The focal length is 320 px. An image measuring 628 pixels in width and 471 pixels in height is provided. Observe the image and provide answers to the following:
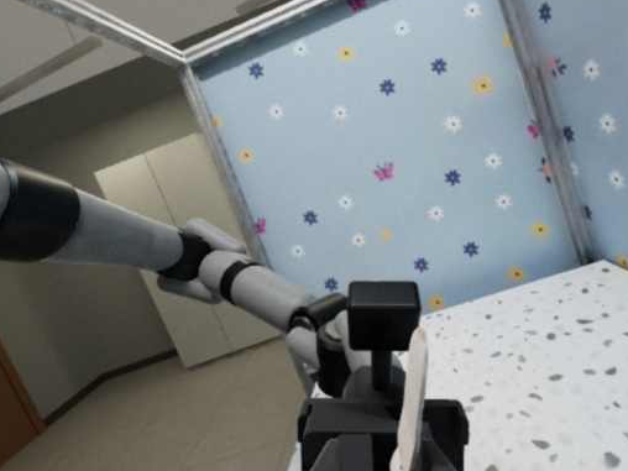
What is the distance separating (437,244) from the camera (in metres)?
0.768

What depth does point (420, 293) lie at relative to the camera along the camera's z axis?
0.806 m

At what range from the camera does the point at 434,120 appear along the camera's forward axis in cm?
70.4

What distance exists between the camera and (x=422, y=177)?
74.1 cm

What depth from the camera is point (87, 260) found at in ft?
1.331

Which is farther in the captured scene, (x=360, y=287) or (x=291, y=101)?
(x=291, y=101)

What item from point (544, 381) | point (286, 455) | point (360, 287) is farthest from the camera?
point (286, 455)

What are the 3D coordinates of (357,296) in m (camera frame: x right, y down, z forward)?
(0.028, 0.033, 0.183)

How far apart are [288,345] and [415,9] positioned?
0.761 metres

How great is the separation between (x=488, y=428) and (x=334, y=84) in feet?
2.403

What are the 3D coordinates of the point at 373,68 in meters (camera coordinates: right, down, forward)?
(0.151, -0.406, 0.714)

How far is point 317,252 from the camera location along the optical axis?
0.853 meters

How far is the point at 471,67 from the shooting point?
0.657 metres

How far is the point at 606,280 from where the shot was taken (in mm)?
563

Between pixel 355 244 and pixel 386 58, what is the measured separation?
1.517 feet

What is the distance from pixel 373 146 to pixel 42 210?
2.011 ft

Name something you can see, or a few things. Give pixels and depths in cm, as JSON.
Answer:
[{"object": "pink wristwatch", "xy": [408, 439], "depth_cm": 8.9}]

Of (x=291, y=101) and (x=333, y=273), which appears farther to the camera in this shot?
(x=333, y=273)
